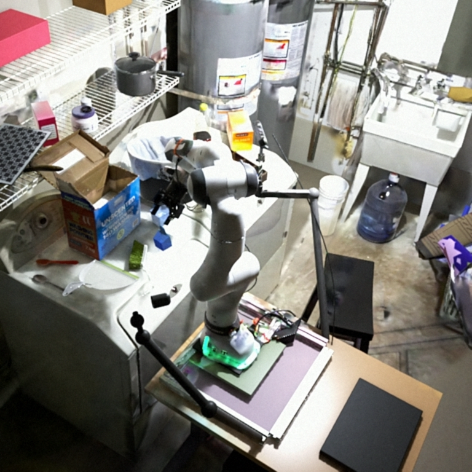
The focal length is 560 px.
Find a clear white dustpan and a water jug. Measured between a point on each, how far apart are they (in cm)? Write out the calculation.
Clear white dustpan: pixel (106, 284), depth ≈ 212.5 cm
Water jug: pixel (386, 204), depth ≈ 359.8 cm
Offset in the image plane ≈ 150.8 cm
Depth offset = 359.8 - 212.5 = 147.3 cm
Total distance = sqrt(offset in the image plane^2 + depth offset^2) = sqrt(150.8^2 + 147.3^2) = 210.8 cm
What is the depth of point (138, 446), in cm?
244.9
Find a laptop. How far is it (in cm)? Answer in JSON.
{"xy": [372, 414], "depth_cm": 192.0}
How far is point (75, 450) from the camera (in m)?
2.554
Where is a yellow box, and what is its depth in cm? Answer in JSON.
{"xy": [239, 119], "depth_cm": 289.8}
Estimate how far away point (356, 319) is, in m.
2.393
